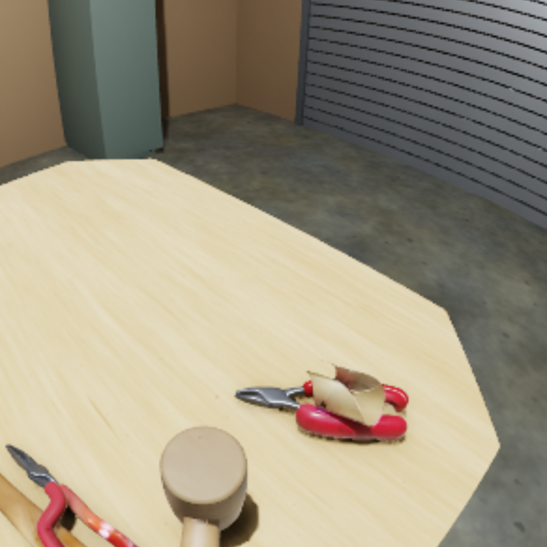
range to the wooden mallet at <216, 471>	238 mm
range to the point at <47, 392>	366 mm
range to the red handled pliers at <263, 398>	376 mm
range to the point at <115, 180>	754 mm
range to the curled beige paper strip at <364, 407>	355 mm
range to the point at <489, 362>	1508 mm
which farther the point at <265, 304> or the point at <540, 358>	the point at <540, 358>
